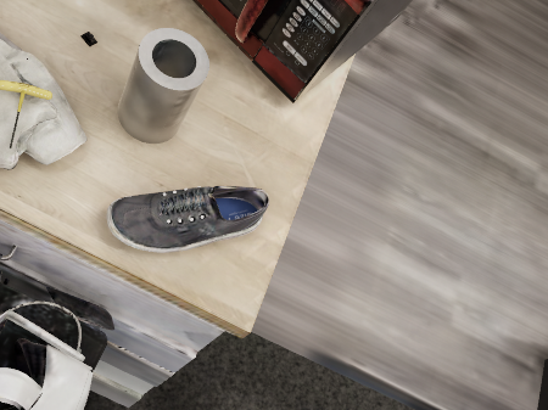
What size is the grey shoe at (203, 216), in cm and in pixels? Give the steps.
Physical size ≈ 24.3 cm
Edge pixels: (109, 229), (266, 208)
Apparent size = √((266 - 109)² + (229 - 208)²) = 158 px
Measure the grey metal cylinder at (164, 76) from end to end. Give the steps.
Physical size ≈ 18.1 cm
Edge pixels: (134, 138), (187, 33)
Apparent size = √((187 - 134)² + (138 - 33)²) = 118 px
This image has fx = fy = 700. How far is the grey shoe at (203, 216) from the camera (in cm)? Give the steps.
Distance from the camera = focal length · physical size / apparent size = 700 · 24.3 / 158 = 107.7 cm
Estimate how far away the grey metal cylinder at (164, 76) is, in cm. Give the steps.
Distance from the camera = focal length · physical size / apparent size = 700 · 18.1 / 118 = 107.4 cm
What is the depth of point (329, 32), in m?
1.032
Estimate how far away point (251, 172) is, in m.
1.122
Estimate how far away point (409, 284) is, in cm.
218.8
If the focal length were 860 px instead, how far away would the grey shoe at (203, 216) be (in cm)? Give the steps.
Distance from the camera = focal length · physical size / apparent size = 860 · 24.3 / 158 = 132.3 cm
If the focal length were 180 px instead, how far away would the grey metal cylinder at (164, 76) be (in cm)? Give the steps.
Distance from the camera = focal length · physical size / apparent size = 180 · 18.1 / 118 = 27.6 cm
